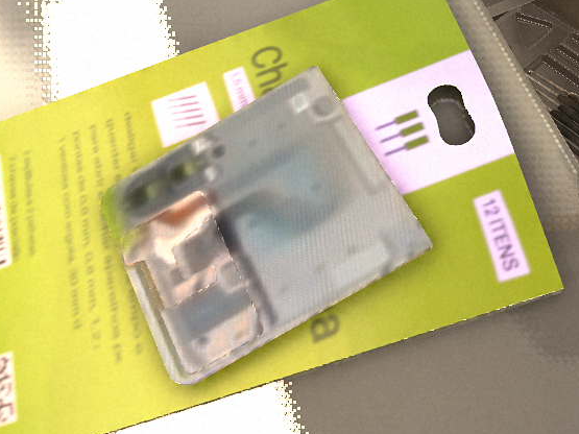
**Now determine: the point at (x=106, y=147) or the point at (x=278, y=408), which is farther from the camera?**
point at (x=106, y=147)

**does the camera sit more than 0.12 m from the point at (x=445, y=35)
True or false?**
True

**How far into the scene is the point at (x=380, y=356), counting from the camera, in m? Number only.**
0.168

